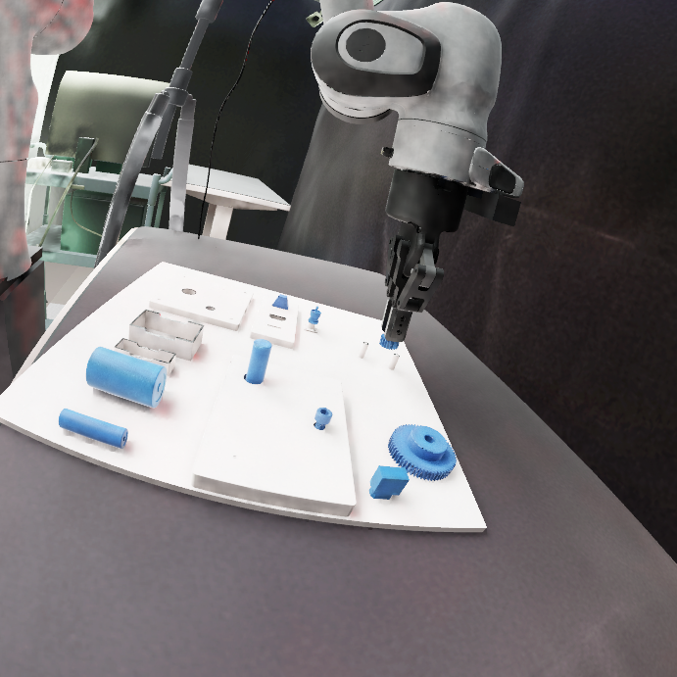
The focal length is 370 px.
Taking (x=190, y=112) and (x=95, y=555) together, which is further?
(x=190, y=112)

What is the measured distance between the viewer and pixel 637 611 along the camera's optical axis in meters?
0.174

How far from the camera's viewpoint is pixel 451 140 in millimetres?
270

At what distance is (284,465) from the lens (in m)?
0.233

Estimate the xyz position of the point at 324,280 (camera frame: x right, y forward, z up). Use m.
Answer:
(-0.027, 0.702, 0.111)

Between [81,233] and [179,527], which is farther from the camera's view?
[81,233]

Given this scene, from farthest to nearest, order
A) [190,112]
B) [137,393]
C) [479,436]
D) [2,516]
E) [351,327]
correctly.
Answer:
[190,112] > [351,327] > [479,436] > [137,393] > [2,516]

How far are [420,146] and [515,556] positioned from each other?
34.6 centimetres

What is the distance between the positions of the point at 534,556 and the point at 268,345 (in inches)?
11.02

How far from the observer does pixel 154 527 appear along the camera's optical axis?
0.576 feet

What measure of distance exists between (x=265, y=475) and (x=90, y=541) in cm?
11.7

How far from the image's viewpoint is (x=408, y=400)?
386 millimetres

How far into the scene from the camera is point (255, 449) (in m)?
0.237

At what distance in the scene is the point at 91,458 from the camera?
191 mm

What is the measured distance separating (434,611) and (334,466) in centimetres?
12.1

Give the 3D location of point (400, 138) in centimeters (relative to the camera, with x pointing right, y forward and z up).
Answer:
(5.5, 29.5, 18.0)

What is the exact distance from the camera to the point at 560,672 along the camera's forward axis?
5.26 inches
